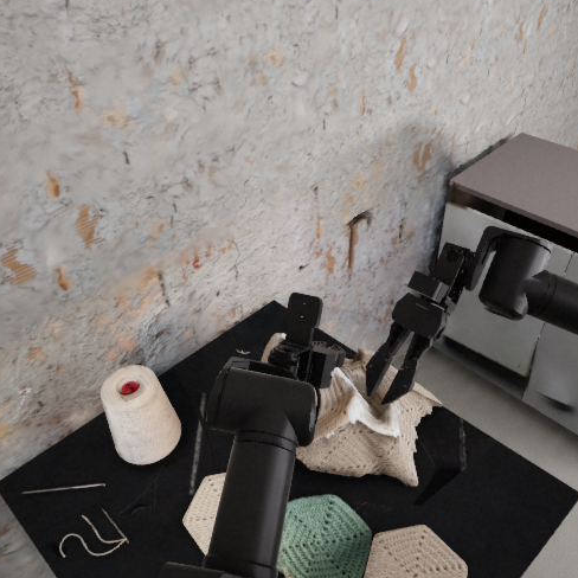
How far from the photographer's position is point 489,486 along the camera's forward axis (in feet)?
3.109

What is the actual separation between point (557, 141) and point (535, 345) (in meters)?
1.097

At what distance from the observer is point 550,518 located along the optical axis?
35.48 inches

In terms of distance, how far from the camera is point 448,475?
966 mm

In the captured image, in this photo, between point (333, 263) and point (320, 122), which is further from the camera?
point (333, 263)

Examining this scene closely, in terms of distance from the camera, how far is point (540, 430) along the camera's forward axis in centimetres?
187.1

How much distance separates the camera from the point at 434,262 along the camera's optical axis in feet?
6.448

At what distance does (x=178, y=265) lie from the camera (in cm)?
107.5

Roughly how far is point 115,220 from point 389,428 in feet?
1.971

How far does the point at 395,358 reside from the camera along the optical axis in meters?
2.115

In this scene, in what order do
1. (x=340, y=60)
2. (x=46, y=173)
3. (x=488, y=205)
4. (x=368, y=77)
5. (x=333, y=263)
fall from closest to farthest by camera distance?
(x=46, y=173) < (x=340, y=60) < (x=368, y=77) < (x=333, y=263) < (x=488, y=205)

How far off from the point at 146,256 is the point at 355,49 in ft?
2.110

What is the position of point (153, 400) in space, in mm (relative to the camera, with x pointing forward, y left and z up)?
(921, 235, -194)

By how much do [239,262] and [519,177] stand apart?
101.7 centimetres

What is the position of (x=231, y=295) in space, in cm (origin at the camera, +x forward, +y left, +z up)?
(122.9, 13.3, -1.5)

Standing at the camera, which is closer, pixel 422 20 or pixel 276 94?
pixel 276 94

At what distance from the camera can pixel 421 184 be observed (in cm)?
165.7

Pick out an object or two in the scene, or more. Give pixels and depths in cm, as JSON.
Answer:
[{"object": "cream cord spool", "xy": [152, 419], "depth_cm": 93.3}]
